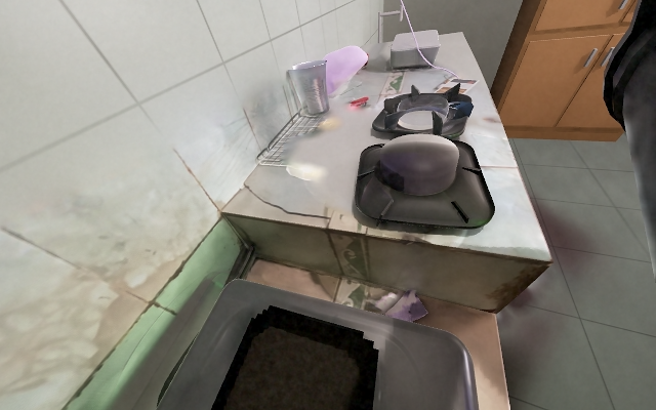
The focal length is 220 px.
- What's the distance to the pan support at (454, 195) from the camera position, in millimetres? Number only.
= 349
- The grey box at (401, 56) and the beaker at (304, 78): which one is nearer to the camera?
= beaker
- How far is the spot at pixel (26, 74) from me, looking through this camera, in millimetres? Number only.
= 222
- The grey box at (401, 56) from the beaker at (304, 78), distance, in millimetres? Number only.
= 470
- How far does the camera sit from the spot at pixel (3, 118), in millimetres? Number only.
= 213
- What's the 3D distance the spot at pixel (47, 268) to the pan support at (454, 195), in millimetres? Number only.
= 550
